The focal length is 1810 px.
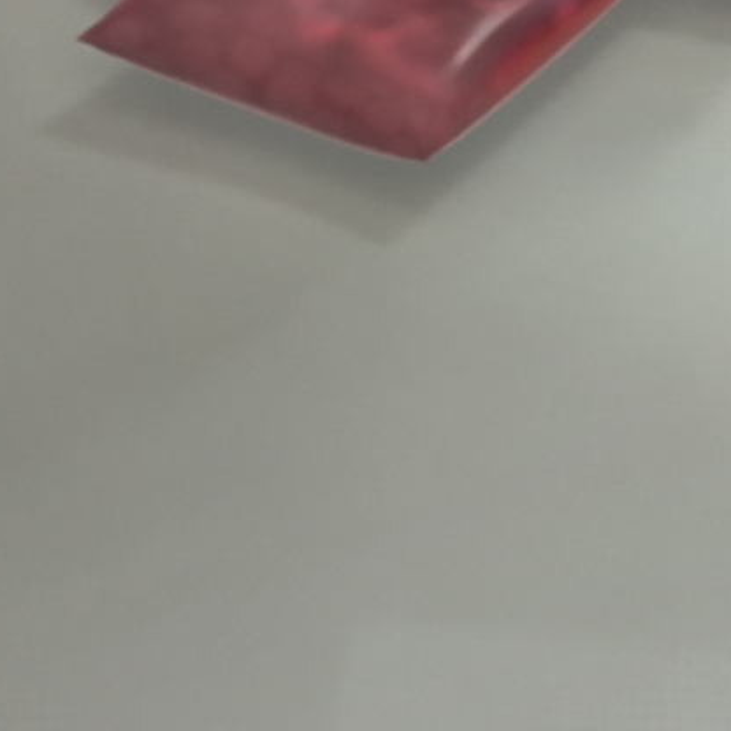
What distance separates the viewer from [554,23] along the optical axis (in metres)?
0.173

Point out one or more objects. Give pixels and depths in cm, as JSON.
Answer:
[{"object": "pinkish-red packet", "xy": [390, 60], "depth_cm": 16.4}]

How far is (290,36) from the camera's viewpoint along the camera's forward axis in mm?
167

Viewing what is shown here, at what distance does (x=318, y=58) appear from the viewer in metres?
0.166

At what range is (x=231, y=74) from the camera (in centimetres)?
16.9

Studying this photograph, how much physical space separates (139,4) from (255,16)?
0.012m

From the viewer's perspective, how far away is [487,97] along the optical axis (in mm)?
165

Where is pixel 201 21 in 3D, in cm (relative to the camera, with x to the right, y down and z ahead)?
(-1.6, -3.3, 17.0)

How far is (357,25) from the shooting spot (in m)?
0.167

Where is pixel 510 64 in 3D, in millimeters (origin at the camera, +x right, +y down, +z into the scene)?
(14, -28, 168)

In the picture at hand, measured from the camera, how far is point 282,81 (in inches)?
6.57

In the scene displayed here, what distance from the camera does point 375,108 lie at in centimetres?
16.2
